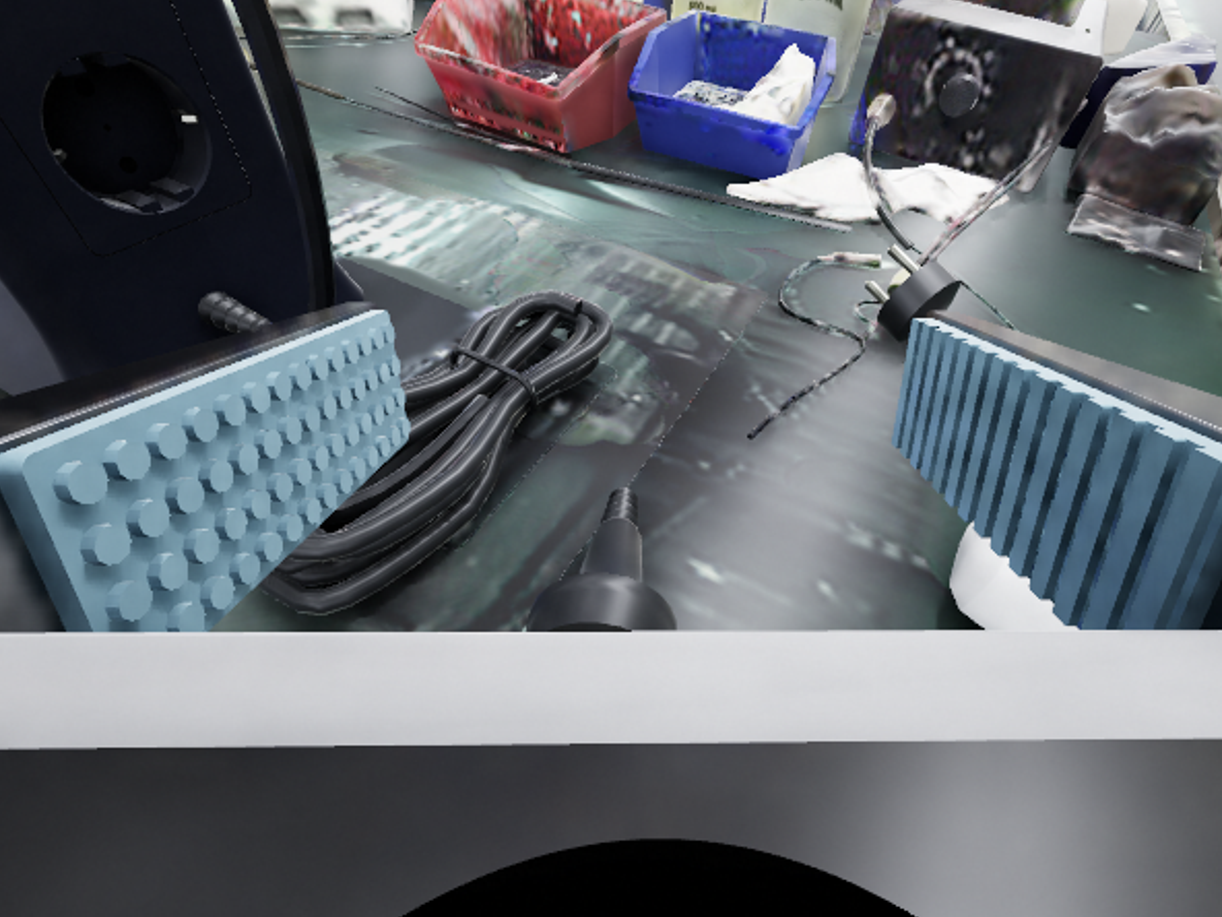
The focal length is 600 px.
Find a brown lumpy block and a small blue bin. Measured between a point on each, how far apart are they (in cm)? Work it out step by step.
Brown lumpy block: pixel (1179, 129), depth ≈ 35.5 cm
Small blue bin: pixel (706, 46), depth ≈ 40.0 cm
Difference in the image plane ≈ 28.8 cm
Depth difference = 40.0 - 35.5 = 4.5 cm
Distance = √(difference in the image plane² + depth difference²) = √(28.8² + 4.5²) = 29.1 cm
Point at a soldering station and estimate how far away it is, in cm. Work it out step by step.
Location: (979, 93)
Edges: (877, 43), (1081, 101)
Size in pixels = √((1081 - 877)² + (101 - 43)²) = 212 px
Actual size ≈ 11.9 cm
Distance = focal length · actual size / size in pixels = 600 · 11.9 / 212 = 33.7 cm
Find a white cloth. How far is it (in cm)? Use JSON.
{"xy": [812, 184], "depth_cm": 33.5}
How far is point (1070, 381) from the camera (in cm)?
6.3
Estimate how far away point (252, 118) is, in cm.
18.0
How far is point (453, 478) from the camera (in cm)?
15.9
